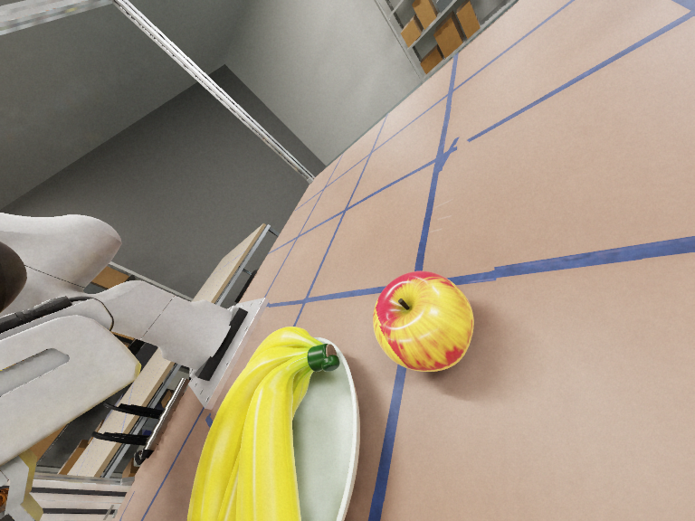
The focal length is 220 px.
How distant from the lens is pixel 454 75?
0.53m

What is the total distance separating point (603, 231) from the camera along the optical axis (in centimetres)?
15.7

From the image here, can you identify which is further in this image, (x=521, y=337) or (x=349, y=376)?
(x=349, y=376)

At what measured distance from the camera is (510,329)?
16.3 cm

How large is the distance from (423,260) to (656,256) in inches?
6.38

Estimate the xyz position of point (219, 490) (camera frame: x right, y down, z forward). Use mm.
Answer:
(-107, 192, 187)

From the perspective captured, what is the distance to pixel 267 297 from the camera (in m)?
0.60

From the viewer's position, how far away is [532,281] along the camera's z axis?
0.17 m

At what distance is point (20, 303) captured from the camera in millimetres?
372

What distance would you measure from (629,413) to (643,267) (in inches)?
3.30

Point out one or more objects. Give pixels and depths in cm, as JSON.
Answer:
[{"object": "apple", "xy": [429, 326], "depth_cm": 14.4}]

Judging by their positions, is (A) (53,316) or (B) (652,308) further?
(A) (53,316)

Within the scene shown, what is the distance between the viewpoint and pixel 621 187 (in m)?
0.16

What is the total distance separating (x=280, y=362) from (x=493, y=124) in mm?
414

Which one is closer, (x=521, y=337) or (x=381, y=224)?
(x=521, y=337)

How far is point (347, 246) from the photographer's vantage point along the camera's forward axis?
1.412 feet

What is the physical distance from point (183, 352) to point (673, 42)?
830mm

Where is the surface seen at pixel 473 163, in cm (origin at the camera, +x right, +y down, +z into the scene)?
(16.9, -13.0, 29.9)
